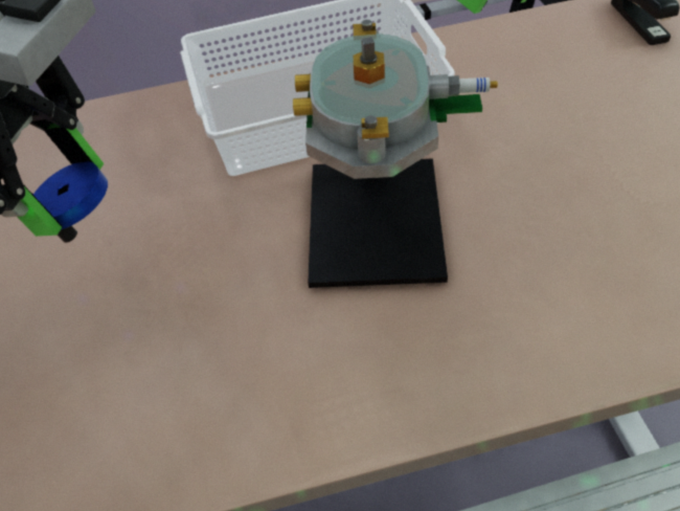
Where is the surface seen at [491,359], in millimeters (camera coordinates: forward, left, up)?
(623, -139, -96)

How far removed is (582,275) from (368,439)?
0.901 ft

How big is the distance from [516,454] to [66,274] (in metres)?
0.992

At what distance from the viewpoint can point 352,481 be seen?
0.565 meters

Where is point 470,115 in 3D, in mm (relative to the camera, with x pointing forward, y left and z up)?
(850, -162, 174)

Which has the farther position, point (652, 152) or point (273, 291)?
point (652, 152)

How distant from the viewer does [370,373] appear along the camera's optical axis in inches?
24.49

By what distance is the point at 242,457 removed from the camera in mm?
577

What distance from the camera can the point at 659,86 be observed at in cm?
86.2

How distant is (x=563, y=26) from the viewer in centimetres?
96.2

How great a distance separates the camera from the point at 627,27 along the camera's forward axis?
37.37 inches

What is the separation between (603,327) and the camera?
63.7 cm

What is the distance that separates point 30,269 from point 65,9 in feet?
1.351

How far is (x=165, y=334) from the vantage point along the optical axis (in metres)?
0.666

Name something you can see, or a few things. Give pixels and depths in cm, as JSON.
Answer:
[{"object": "white basket", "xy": [228, 110], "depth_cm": 88.5}, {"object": "blue disc", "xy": [55, 194], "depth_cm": 53.2}, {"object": "cover", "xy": [355, 87], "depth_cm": 57.1}, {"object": "housing", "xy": [405, 127], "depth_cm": 55.7}, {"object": "plug", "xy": [484, 83], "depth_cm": 58.5}, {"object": "black stapler", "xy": [640, 10], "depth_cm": 95.5}]

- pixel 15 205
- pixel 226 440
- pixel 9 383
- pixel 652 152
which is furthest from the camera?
pixel 652 152

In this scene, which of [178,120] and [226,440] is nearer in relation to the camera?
[226,440]

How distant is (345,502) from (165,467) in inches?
32.60
